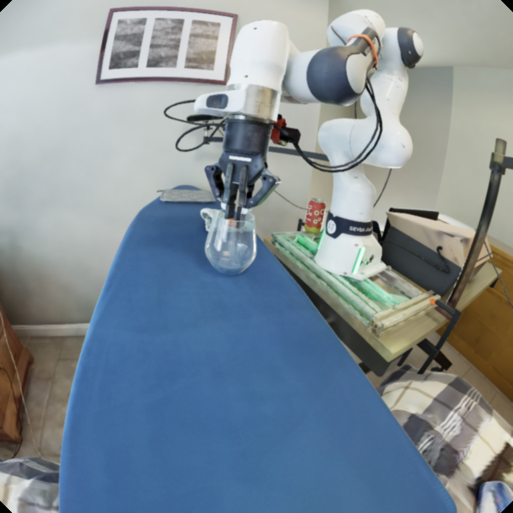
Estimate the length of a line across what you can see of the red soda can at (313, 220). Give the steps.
True size ≈ 12.6 cm
Edge pixels: (311, 233), (318, 199)
Apparent size = √((318 − 311)² + (233 − 199)²) = 35 px
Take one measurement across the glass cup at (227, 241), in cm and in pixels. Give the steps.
True size ≈ 8.6 cm
Edge pixels: (207, 238), (256, 246)
Apparent size = √((256 − 207)² + (246 − 238)²) = 50 px
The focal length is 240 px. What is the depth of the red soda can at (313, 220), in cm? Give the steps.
Depth = focal length × true size ÷ apparent size = 240 × 12.6 ÷ 35 = 86.4 cm
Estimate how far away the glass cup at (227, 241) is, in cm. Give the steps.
Depth = focal length × true size ÷ apparent size = 240 × 8.6 ÷ 50 = 41.3 cm
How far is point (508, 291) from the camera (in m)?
1.006
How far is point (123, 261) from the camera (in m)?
0.417
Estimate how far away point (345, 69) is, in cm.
25.1
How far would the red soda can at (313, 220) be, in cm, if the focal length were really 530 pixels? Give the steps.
Depth = focal length × true size ÷ apparent size = 530 × 12.6 ÷ 35 = 190.8 cm
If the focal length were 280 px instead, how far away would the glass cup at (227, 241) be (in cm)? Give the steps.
Depth = focal length × true size ÷ apparent size = 280 × 8.6 ÷ 50 = 48.2 cm
